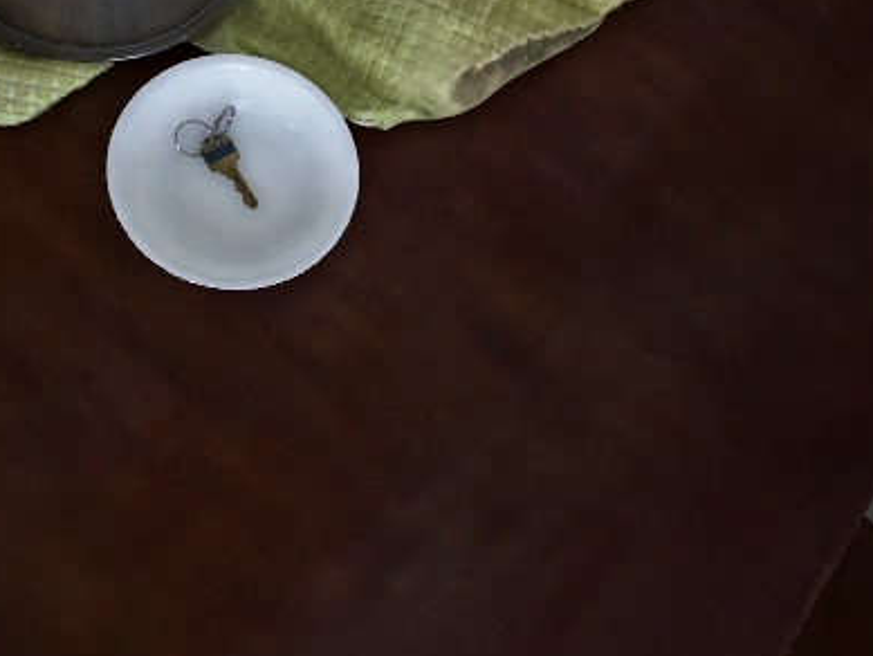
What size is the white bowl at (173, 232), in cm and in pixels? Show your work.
Real size ≈ 13.7 cm
Edge pixels: (145, 85), (320, 260)
Size in the image = sqrt((320 - 145)^2 + (260 - 85)^2) = 247 px
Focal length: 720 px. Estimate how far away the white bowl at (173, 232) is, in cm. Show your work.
Depth = focal length * real size / size in the image = 720 * 13.7 / 247 = 39.9 cm
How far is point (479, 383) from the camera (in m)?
0.455
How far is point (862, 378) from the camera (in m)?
0.517
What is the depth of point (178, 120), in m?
0.424
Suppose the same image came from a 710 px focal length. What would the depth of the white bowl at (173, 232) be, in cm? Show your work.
Depth = focal length * real size / size in the image = 710 * 13.7 / 247 = 39.4 cm
